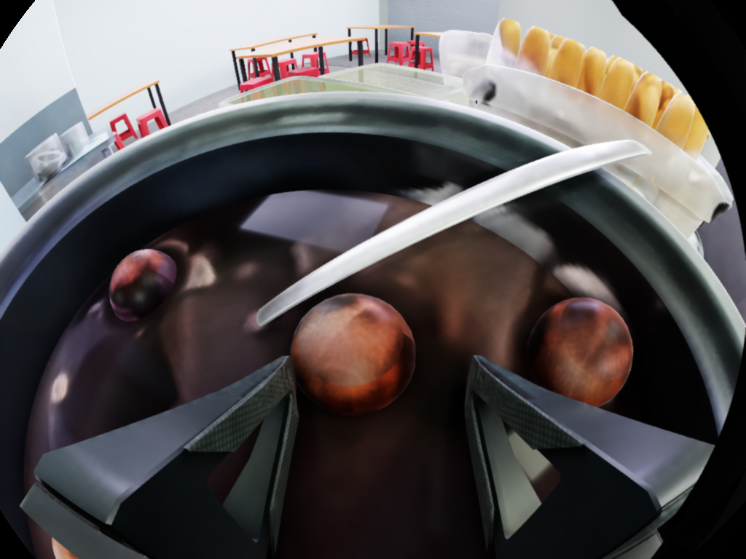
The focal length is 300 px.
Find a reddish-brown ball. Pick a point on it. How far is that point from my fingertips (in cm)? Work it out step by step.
Where the fingertips would meet: pixel (379, 375), depth ≈ 9.7 cm
Reddish-brown ball: pixel (342, 367), depth ≈ 8.9 cm
Forward = object depth - fingertip depth = 8.9 - 9.7 = -0.8 cm
Right of the fingertips ≈ -1.2 cm
Down from the fingertips ≈ -0.5 cm
Distance = √(forward² + right² + down²) = √((-0.8)² + (-1.2)² + (-0.5)²) = 1.5 cm
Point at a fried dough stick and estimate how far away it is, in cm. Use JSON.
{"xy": [668, 123], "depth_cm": 19.0}
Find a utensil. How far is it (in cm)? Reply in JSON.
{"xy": [493, 196], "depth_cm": 9.8}
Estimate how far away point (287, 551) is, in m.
0.07
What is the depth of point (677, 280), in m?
0.07
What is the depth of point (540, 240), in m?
0.13
